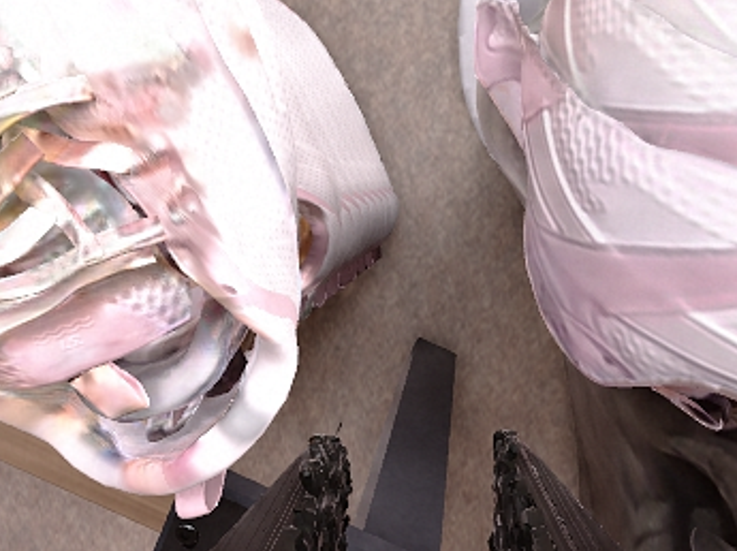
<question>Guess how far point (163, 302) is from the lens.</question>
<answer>Approx. 0.178 meters</answer>
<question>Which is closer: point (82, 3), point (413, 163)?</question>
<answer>Point (82, 3)</answer>
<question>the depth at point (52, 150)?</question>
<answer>Approx. 0.151 meters</answer>
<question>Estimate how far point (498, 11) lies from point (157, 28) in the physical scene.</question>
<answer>Approx. 0.125 meters</answer>
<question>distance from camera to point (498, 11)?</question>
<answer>Approx. 0.239 meters</answer>
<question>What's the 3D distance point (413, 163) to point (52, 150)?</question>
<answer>Approx. 0.465 meters</answer>
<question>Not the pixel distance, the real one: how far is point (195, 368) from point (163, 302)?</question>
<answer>Approx. 0.036 meters</answer>
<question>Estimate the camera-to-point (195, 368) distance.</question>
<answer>Approx. 0.207 meters</answer>
